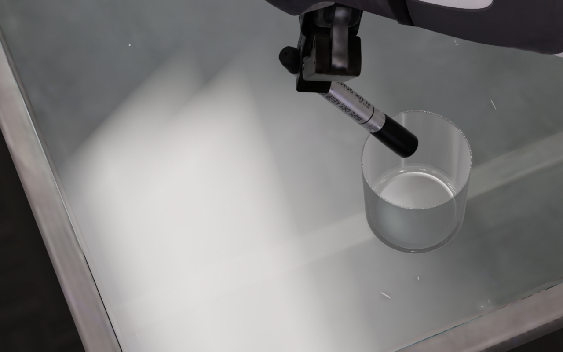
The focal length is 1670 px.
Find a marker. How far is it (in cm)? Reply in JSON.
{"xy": [341, 91], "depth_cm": 108.5}
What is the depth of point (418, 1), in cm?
66.7
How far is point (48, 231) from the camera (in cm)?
130.4
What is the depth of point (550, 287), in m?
1.26
